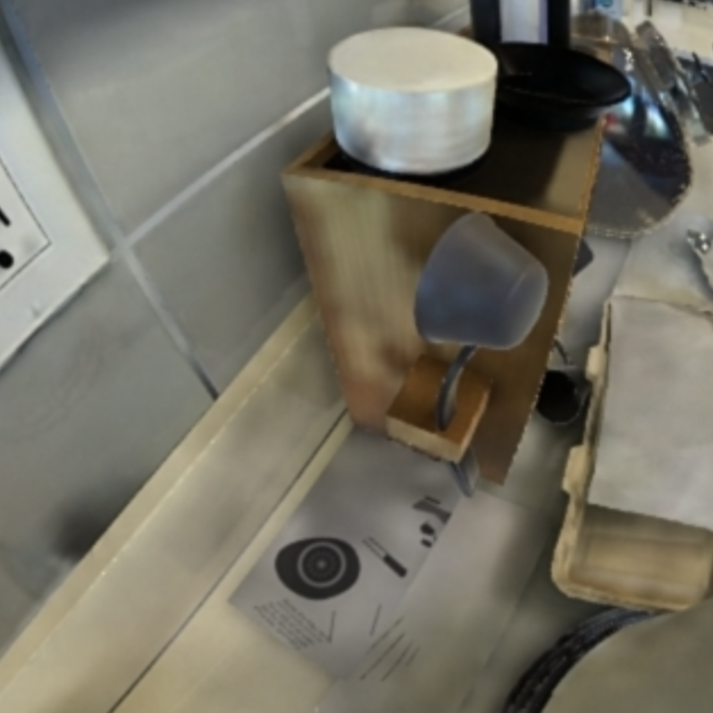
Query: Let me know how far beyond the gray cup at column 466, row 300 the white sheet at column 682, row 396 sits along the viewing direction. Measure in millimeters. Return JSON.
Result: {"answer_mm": 129}
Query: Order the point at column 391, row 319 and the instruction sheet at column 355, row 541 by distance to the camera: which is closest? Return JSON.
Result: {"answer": "point at column 391, row 319"}
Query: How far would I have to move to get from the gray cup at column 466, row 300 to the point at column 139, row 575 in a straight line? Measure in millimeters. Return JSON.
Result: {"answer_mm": 201}
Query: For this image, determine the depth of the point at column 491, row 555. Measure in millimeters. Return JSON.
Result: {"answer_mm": 256}
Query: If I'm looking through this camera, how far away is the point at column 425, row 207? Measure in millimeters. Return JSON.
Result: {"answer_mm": 150}
